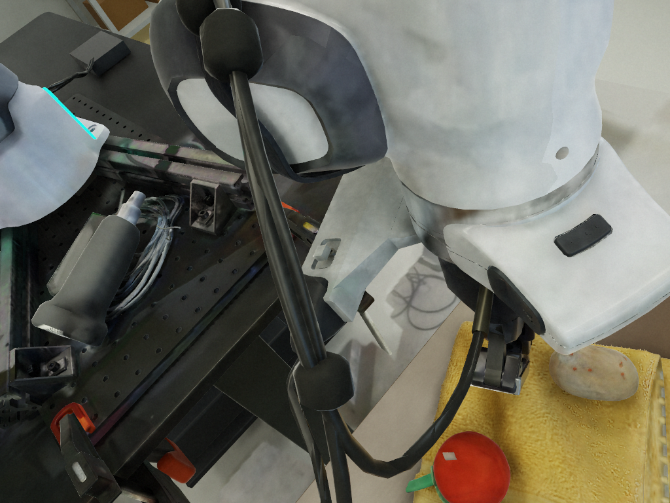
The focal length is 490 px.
**Is the toy potato seen at 583,380 nearer the camera than the spot at 43,212 is?**
yes

**Is it the case that the red tomato toy seen at 470,475 lies farther from the camera than the spot at 326,458?**
no

**How far is the spot at 636,16 from me, looking through this camera? In cm, please. Number only.**
165.0

**How far into the scene is the spot at 103,501, counting from the camera? In cm, please. Number only.**
36.6

**What depth would a depth sensor at the camera report for the spot at 68,487? In cm, please. Number only.**
40.9

**Estimate the distance from the camera to the spot at 95,277. In cm, please. Number only.**
46.3

**Depth estimate for the spot at 537,464, please. In cm, please. Number only.**
33.7

